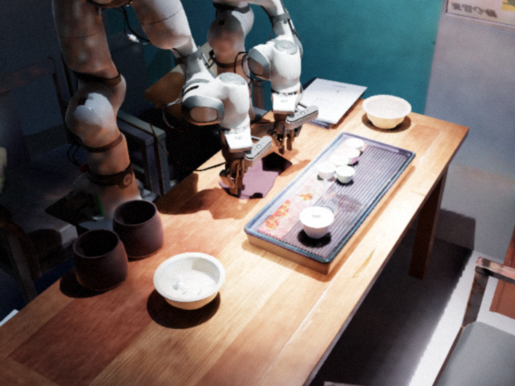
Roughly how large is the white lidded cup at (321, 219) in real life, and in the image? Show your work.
Physical size ≈ 8.5 cm
Edges: (303, 226), (333, 216)
Size in pixels = √((333 - 303)² + (226 - 216)²) = 32 px
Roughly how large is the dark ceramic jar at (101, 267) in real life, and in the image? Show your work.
Physical size ≈ 15.4 cm
Edges: (92, 229), (107, 289)
Size in pixels = √((107 - 92)² + (289 - 229)²) = 62 px
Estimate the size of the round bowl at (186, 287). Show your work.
Physical size ≈ 16.0 cm
Edges: (167, 301), (212, 256)
Size in pixels = √((212 - 167)² + (301 - 256)²) = 64 px
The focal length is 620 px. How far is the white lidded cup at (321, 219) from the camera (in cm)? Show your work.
Depth = focal length × physical size / size in pixels = 620 × 8.5 / 32 = 164.7 cm
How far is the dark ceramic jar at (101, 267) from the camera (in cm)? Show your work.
Depth = focal length × physical size / size in pixels = 620 × 15.4 / 62 = 154.0 cm
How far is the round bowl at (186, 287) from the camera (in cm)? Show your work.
Depth = focal length × physical size / size in pixels = 620 × 16.0 / 64 = 155.0 cm
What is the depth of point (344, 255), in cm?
163.6
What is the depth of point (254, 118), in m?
2.213
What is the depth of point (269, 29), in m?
2.638
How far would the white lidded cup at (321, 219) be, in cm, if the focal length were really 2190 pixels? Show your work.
Depth = focal length × physical size / size in pixels = 2190 × 8.5 / 32 = 581.7 cm
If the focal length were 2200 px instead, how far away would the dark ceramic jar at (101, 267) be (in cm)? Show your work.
Depth = focal length × physical size / size in pixels = 2200 × 15.4 / 62 = 546.5 cm
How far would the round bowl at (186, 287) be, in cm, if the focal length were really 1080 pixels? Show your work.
Depth = focal length × physical size / size in pixels = 1080 × 16.0 / 64 = 270.0 cm
